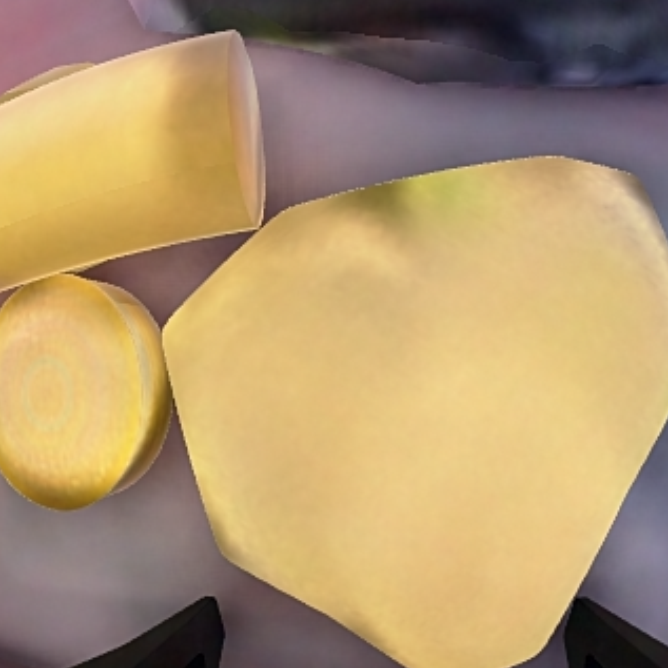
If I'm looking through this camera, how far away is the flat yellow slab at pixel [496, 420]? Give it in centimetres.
8.4 cm.
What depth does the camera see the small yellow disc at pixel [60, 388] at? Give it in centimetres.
9.8 cm.
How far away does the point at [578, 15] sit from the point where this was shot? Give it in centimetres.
8.1 cm.
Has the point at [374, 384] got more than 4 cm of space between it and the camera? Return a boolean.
True
